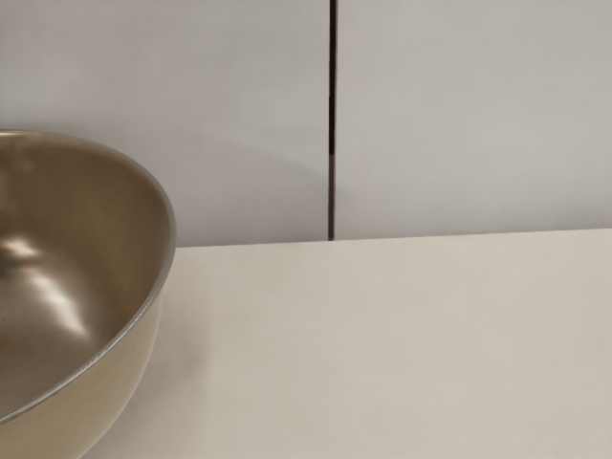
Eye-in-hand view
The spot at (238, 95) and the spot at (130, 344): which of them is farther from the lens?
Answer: The spot at (238, 95).
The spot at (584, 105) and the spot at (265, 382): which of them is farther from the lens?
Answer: The spot at (584, 105).
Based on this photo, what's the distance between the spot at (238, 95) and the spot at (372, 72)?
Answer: 3.1 in.
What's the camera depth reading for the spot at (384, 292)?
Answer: 17.5 in.
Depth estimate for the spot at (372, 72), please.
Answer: 16.5 in.
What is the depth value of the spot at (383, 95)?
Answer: 16.9 in.
